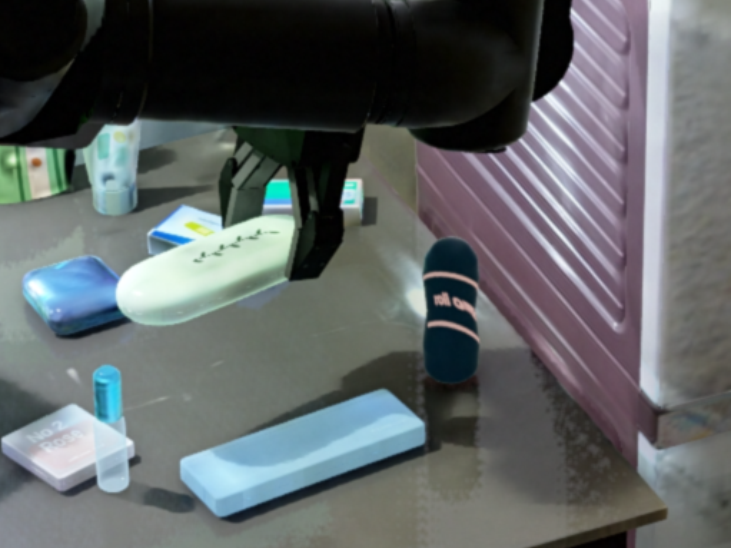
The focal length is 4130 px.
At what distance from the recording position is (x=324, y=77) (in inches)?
94.50

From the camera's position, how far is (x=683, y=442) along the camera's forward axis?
299.5 cm

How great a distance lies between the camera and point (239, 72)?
7.830 feet

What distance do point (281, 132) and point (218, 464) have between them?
23.4cm

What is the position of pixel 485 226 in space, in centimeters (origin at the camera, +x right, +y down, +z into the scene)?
(9.3, -3.7, 320.6)

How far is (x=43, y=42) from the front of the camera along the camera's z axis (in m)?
2.328

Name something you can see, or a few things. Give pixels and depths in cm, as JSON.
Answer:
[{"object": "blue capped bottle", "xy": [110, 470], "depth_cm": 284.1}, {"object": "shiny blue block", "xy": [83, 301], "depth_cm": 301.7}, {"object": "blue rectangular block", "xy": [278, 460], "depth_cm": 285.2}, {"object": "dark blue deodorant", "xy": [449, 275], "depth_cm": 290.2}, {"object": "pale pink square box", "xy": [62, 465], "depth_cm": 285.9}, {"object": "pale oval case", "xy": [238, 275], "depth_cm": 284.1}]

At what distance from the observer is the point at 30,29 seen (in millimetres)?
2330

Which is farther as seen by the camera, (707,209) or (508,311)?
(508,311)

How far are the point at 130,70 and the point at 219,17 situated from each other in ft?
0.204

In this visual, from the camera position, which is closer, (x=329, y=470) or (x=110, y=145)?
(x=329, y=470)

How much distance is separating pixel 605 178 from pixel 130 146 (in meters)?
0.390

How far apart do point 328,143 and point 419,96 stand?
1.322 feet

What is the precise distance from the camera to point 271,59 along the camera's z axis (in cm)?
239.0

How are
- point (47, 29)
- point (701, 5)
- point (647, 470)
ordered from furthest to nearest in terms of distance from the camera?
1. point (647, 470)
2. point (701, 5)
3. point (47, 29)

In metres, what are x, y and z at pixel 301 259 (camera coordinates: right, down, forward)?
(-0.044, -0.010, 2.847)

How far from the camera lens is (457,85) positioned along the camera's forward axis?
95.72 inches

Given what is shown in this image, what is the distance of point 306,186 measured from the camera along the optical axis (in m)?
2.849
